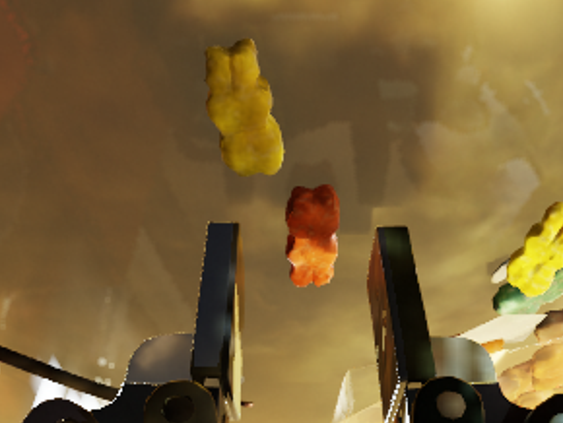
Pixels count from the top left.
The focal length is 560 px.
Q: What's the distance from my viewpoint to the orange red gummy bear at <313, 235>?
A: approx. 127mm
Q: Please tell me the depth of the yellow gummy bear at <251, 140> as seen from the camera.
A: approx. 108mm
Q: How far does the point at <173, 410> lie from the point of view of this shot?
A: approx. 84mm
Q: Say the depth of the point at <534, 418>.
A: approx. 80mm
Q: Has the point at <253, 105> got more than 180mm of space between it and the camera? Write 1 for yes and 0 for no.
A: 0
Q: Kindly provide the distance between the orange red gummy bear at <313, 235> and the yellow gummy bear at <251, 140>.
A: approx. 30mm
